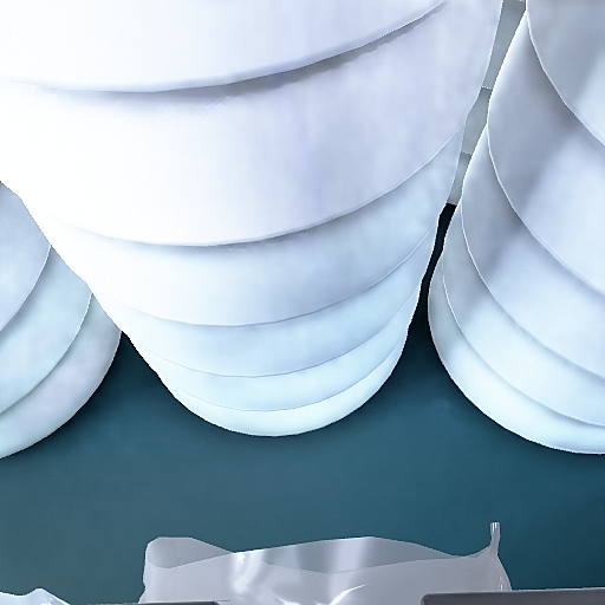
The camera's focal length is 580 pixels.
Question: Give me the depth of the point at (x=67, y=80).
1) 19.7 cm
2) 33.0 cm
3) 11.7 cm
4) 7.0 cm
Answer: 4

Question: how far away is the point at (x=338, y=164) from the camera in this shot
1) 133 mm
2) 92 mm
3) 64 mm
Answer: 2

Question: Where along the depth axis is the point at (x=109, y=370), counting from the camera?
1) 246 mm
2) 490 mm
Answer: 1

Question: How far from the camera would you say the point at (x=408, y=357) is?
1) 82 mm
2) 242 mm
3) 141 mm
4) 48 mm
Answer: 2

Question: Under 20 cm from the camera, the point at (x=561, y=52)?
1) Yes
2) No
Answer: 1

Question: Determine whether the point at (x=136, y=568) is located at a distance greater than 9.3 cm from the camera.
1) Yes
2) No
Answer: 1

